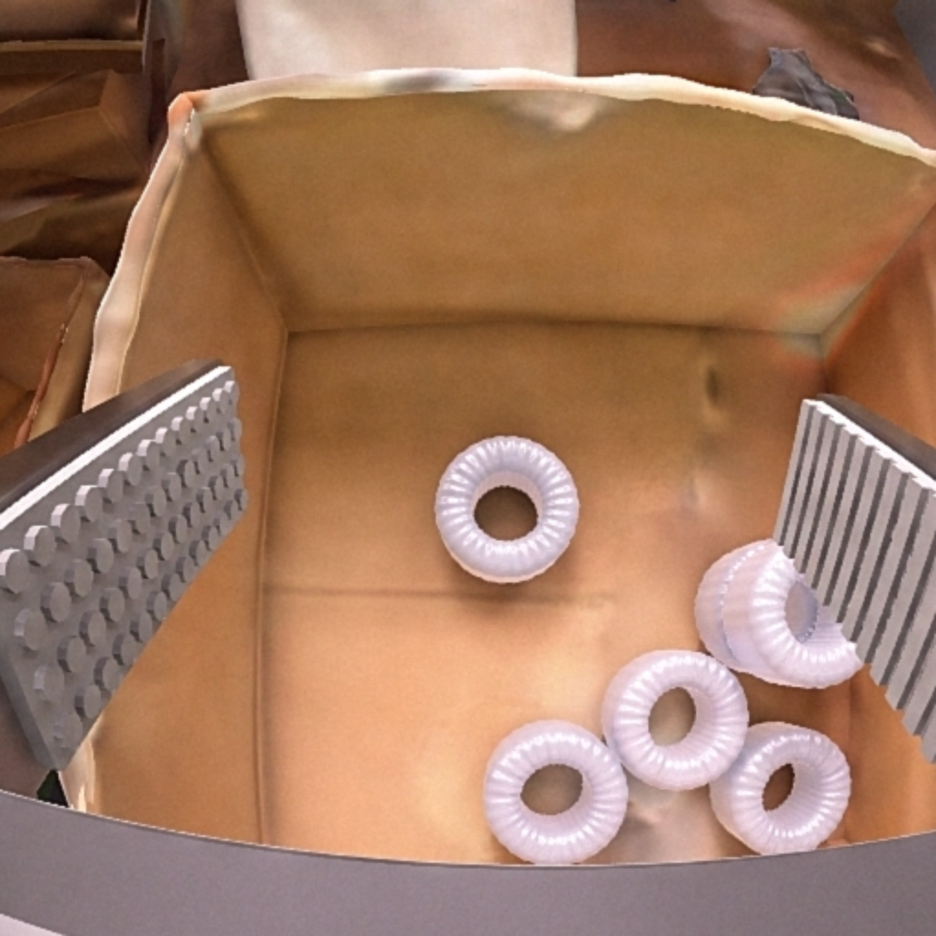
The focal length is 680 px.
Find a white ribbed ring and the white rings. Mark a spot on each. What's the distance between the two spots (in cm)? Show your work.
White ribbed ring: at (528, 557), depth ≈ 29.6 cm
White rings: at (515, 821), depth ≈ 27.7 cm
Gap in the image plane ≈ 11.5 cm
Depth gap = 29.6 - 27.7 = 1.9 cm
Total distance = √(gap in the image plane² + depth gap²) = √(11.5² + 1.9²) = 11.7 cm
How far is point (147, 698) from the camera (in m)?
0.192
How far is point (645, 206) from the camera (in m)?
0.257
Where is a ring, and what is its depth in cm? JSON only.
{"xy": [737, 784], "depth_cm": 28.7}
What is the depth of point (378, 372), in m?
0.350
